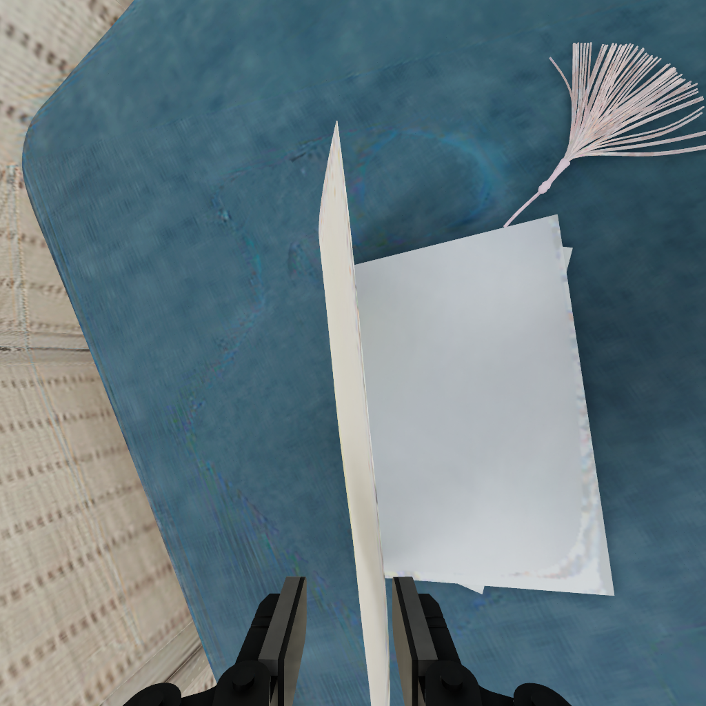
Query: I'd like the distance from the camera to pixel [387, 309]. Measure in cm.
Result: 23.5 cm or so.
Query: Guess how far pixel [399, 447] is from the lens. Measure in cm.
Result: That's 23.0 cm.
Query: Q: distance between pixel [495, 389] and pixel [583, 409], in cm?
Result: 4.7 cm or so.
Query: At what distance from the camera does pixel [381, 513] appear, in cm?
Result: Somewhere near 23.3 cm.
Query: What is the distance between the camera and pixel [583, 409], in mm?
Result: It's roughly 197 mm from the lens.
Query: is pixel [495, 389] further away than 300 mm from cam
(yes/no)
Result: no
